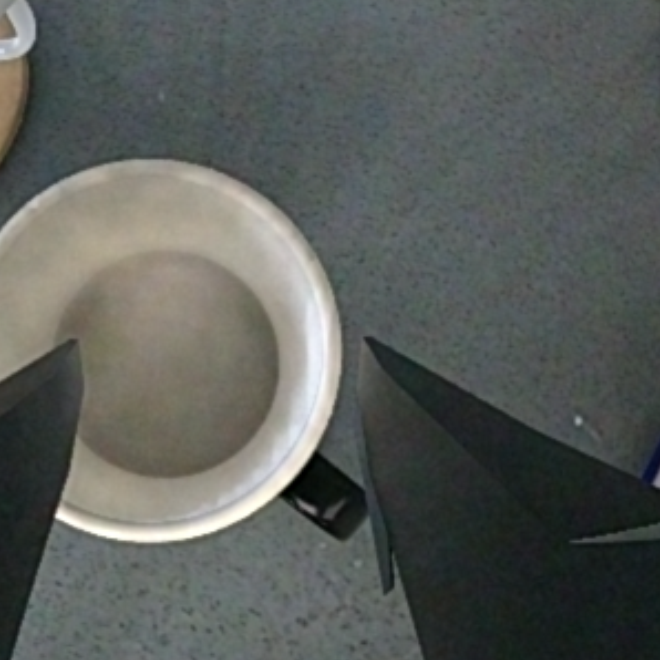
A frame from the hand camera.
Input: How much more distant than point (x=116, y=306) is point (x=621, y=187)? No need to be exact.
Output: The difference in camera distance, point (x=621, y=187) minus point (x=116, y=306), is 2 in.
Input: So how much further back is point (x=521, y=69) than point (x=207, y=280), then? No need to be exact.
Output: The range offset of point (x=521, y=69) beyond point (x=207, y=280) is 2 in.
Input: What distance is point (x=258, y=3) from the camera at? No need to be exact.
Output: From where the picture was taken, point (x=258, y=3) is about 10 in away.
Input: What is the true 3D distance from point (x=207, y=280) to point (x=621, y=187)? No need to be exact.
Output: The actual distance between point (x=207, y=280) and point (x=621, y=187) is close to 8 in.
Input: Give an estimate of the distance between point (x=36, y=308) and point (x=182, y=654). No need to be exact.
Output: The distance of point (x=36, y=308) from point (x=182, y=654) is about 6 in.
